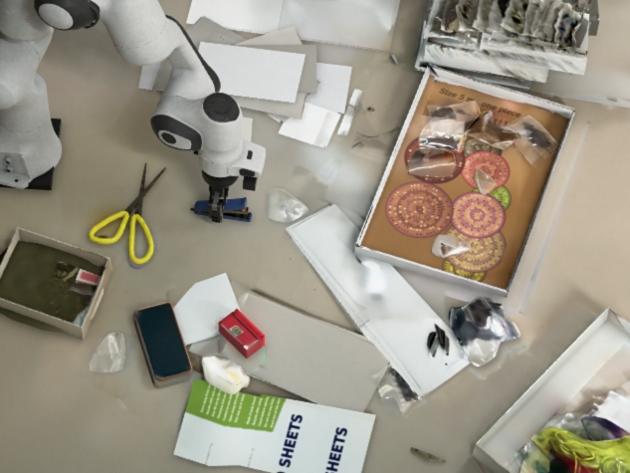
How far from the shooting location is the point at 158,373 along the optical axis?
4.292 meters

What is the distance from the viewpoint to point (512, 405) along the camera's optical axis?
4284 mm

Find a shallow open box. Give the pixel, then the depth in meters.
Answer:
(71, 308), 4.361 meters

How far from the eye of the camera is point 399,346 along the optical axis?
4.346m

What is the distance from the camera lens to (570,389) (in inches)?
169.27

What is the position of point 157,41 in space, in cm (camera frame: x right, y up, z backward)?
(-29.1, 36.1, -406.7)

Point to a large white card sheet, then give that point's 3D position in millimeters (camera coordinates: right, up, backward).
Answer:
(364, 295), at (100, -118, -4409)

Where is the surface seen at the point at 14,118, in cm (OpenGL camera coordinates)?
(-59.9, 23.6, -438.2)

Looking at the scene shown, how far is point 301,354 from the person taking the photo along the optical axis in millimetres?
4328

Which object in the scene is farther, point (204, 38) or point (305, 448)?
point (204, 38)

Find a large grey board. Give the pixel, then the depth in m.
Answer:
(291, 339), 4.348 m

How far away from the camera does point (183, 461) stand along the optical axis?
13.779ft

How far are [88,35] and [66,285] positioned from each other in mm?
652

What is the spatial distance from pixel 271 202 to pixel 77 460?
27.54 inches

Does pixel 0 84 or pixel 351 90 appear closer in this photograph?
pixel 0 84

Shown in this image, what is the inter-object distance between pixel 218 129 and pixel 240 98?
0.472 m

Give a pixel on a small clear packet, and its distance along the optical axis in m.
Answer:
[401,394], 4.288 m

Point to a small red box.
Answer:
(248, 338)

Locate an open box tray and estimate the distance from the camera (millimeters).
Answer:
(404, 214), 4517 millimeters

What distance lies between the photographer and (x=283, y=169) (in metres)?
4.580

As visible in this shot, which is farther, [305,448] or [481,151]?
[481,151]

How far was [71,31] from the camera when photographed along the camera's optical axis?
4769mm

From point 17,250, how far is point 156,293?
11.69 inches
